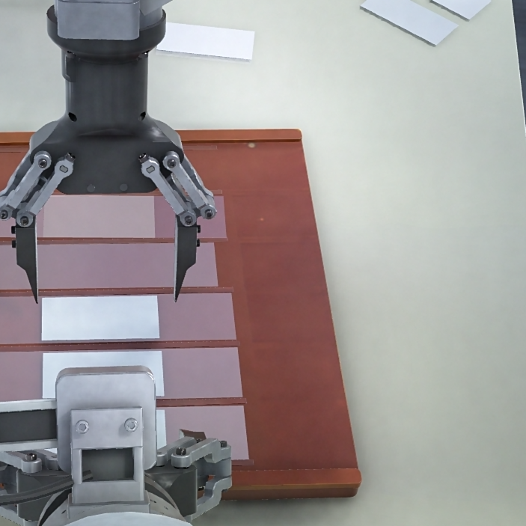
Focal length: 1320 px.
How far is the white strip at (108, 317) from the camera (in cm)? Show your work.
Actual size ≈ 7.6 cm
Opposite edges: (41, 319), (158, 317)
Apparent size = √((158 − 41)² + (319 − 317)²) = 117 px
Depth = focal length × actual size / apparent size = 1320 × 7.6 / 117 = 85.7 cm
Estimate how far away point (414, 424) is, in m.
0.843
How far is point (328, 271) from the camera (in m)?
0.923
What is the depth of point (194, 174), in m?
0.832
